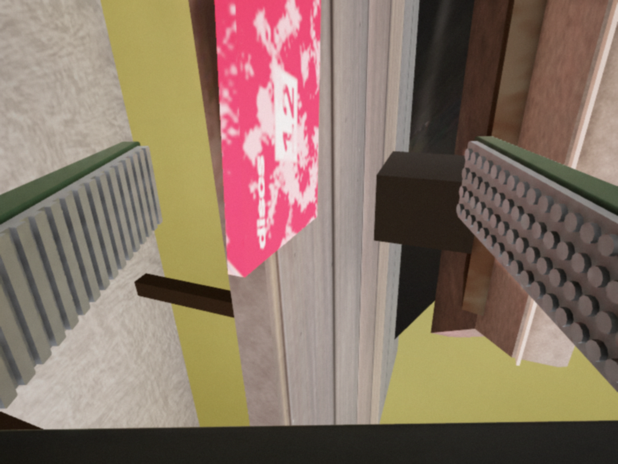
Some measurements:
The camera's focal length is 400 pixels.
measured depth of the spot at pixel 511,333 (centimeters)	34.7
range to the spot at pixel 253,126 (centimeters)	14.7
the red box at pixel 280,130 depth estimate (centimeters)	17.0
the spot at pixel 562,139 observed depth (centimeters)	26.5
the spot at pixel 460,26 range from camera (centimeters)	56.4
the spot at pixel 56,185 range from camera (centimeters)	7.1
